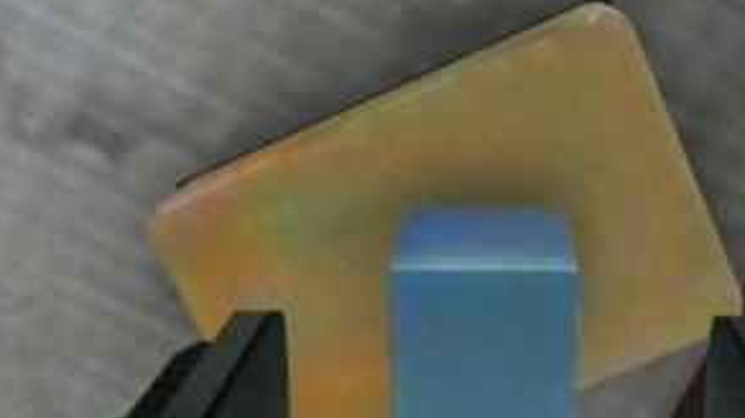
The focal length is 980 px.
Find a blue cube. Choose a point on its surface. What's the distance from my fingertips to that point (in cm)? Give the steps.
Where the fingertips would meet: pixel (497, 371), depth ≈ 15.3 cm
Blue cube: pixel (516, 350), depth ≈ 16.7 cm
Forward = object depth - fingertip depth = 16.7 - 15.3 = 1.4 cm
Right of the fingertips ≈ 0.3 cm
Down from the fingertips ≈ -0.1 cm
Distance = sqrt(forward^2 + right^2 + down^2) = sqrt(1.4^2 + 0.3^2 + (-0.1)^2) = 1.4 cm
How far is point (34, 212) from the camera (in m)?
0.23
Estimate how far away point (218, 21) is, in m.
0.22
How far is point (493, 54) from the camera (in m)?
0.20
